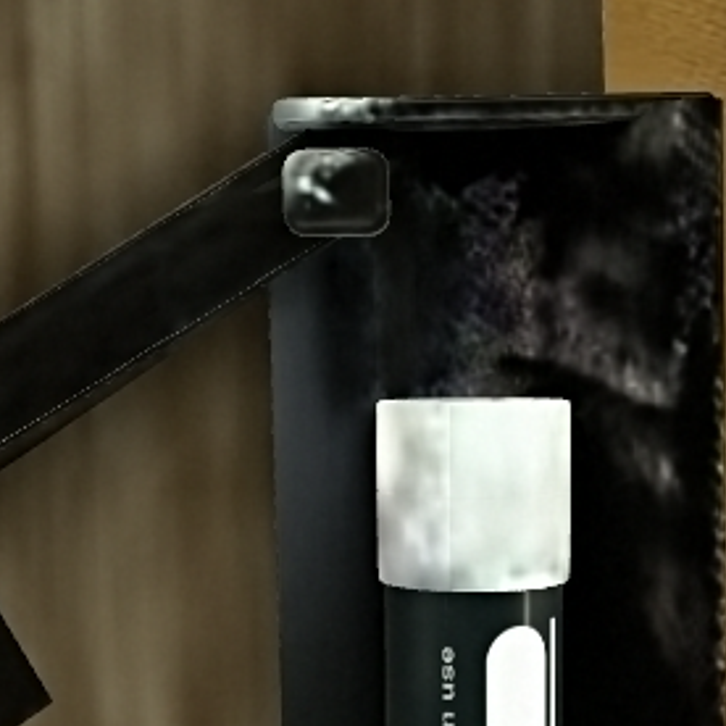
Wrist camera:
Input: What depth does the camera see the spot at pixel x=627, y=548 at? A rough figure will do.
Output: Approximately 16 centimeters
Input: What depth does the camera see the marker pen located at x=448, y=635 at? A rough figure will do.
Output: Approximately 15 centimeters
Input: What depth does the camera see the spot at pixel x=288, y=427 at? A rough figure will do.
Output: Approximately 17 centimeters
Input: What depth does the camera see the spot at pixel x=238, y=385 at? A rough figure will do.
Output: Approximately 17 centimeters
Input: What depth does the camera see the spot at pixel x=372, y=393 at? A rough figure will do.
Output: Approximately 17 centimeters
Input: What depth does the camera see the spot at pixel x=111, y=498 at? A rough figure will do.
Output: Approximately 17 centimeters
